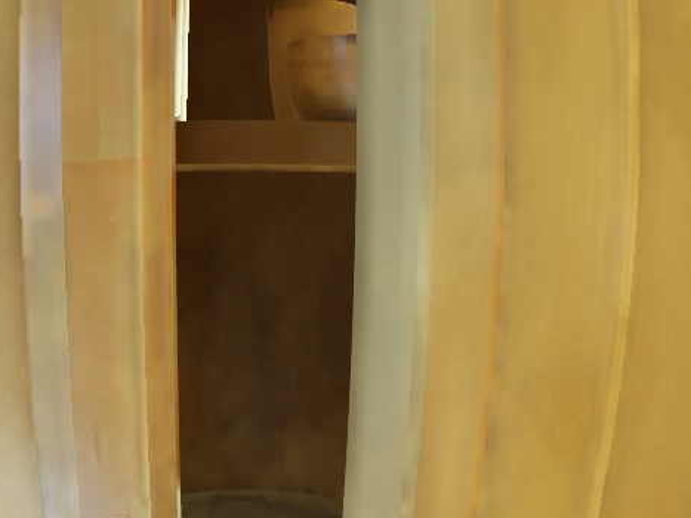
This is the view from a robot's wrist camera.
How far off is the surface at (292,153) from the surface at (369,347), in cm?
22.1

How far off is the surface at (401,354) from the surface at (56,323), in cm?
19.7

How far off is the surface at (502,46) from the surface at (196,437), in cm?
55.2

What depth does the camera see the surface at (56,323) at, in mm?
256

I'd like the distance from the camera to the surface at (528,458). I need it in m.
0.104

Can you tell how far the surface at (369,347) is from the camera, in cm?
10.2

